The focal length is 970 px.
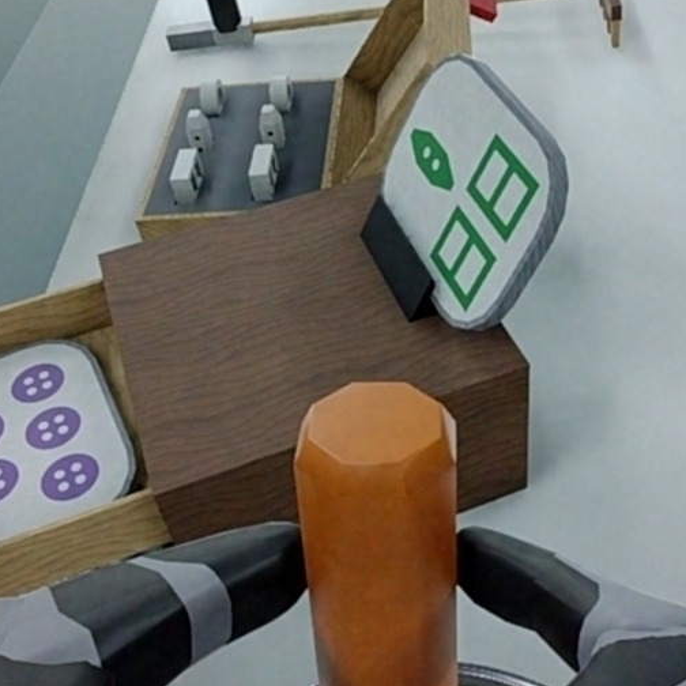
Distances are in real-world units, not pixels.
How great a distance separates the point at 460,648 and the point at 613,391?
154 millimetres

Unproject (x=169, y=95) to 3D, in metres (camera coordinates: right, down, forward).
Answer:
(-0.129, -0.184, 0.717)

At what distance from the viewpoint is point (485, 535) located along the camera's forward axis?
0.472 feet

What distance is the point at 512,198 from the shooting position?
14.11 inches

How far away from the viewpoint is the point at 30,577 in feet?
1.245

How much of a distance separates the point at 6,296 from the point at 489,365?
66.12 inches

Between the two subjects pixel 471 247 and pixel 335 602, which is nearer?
pixel 335 602

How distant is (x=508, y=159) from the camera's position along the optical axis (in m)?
0.362

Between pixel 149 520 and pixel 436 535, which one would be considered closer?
pixel 436 535

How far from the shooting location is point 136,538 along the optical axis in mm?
385

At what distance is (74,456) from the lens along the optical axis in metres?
0.415

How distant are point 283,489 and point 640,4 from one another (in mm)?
546

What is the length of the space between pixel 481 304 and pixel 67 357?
0.202 meters

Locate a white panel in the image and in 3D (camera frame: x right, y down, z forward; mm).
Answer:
(478, 173), at (54, -67, 379)

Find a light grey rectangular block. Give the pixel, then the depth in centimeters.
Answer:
(181, 183), 58.4 centimeters

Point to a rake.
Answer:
(222,27)

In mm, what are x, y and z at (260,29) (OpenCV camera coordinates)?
(-64, -245, 747)

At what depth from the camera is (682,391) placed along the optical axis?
46.8 centimetres

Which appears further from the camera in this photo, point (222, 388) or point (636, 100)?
point (636, 100)

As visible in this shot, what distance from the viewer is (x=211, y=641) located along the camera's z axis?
5.26 inches
